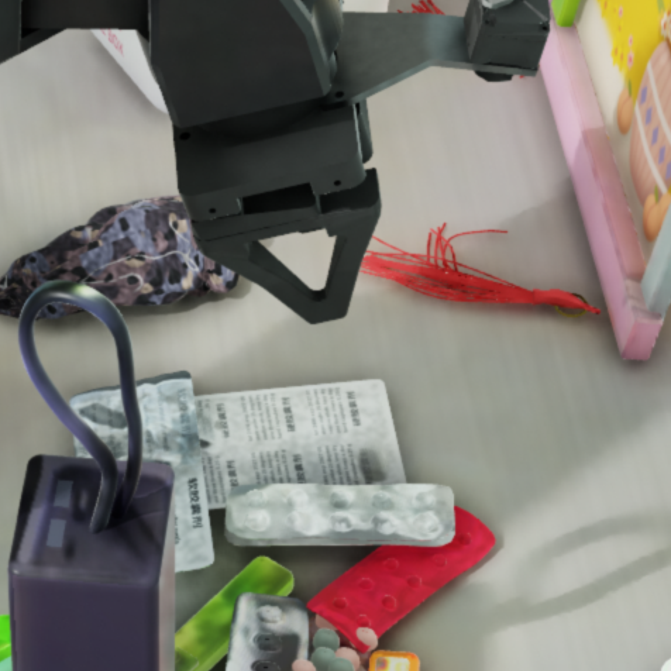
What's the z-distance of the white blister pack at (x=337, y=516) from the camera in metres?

The white blister pack at (x=337, y=516) sits about 1.34 metres away.

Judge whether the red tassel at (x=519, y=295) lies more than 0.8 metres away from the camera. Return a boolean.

true

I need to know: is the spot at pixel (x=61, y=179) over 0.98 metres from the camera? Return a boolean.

true

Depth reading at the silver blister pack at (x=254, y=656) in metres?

It's roughly 1.31 metres from the lens.

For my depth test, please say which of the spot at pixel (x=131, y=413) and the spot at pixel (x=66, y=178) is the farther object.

The spot at pixel (x=66, y=178) is deeper.

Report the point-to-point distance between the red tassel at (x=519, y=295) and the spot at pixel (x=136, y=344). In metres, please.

About 0.16 metres, straight-line.

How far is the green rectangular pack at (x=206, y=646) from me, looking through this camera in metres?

I'd estimate 1.31 metres.

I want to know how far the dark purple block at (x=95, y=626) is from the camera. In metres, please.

About 1.19 metres from the camera.

